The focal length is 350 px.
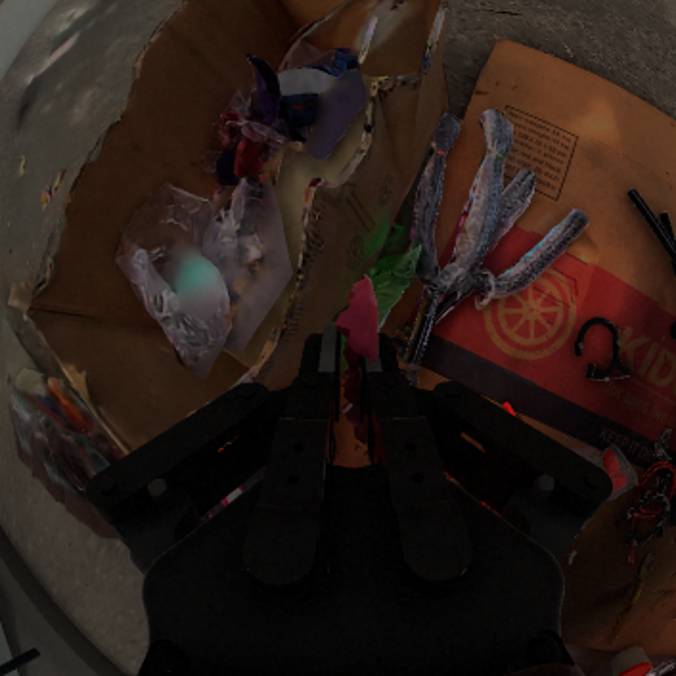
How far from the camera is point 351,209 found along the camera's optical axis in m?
0.40

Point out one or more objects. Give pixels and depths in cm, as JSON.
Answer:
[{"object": "clear plastic bag", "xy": [196, 299], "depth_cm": 43.7}, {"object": "pink scrap", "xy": [353, 318], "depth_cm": 11.9}, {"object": "bubble wrapped black fork", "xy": [475, 236], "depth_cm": 50.0}, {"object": "black brake caliper", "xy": [617, 362], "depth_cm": 48.0}]

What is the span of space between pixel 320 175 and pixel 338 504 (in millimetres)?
512

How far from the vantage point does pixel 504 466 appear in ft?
0.27

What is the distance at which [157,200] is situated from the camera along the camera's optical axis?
1.500 ft

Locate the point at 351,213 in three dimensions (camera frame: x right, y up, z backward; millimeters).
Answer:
(16, 152, -414)

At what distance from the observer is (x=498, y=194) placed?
19.60 inches

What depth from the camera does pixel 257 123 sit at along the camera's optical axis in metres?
0.46

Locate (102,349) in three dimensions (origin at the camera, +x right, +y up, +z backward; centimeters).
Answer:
(-30.4, -2.3, -39.0)

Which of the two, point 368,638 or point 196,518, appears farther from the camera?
point 196,518

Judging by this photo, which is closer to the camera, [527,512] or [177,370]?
[527,512]

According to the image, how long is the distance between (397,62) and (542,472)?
65.8cm

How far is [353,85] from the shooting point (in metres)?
0.45

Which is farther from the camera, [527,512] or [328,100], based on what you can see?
[328,100]

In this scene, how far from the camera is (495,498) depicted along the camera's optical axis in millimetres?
87

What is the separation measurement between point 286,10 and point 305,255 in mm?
513

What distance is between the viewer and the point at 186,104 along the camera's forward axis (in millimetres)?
419

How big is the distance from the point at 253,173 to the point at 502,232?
41.5 centimetres
